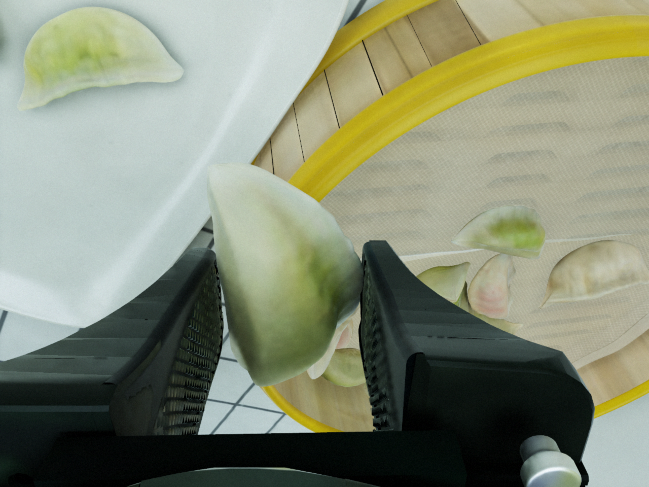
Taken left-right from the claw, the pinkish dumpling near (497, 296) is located 9.5 centimetres to the right.
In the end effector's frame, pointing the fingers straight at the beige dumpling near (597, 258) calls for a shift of 14.6 centimetres to the right and 6.7 centimetres down.
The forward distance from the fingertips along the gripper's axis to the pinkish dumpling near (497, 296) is 11.6 centimetres.
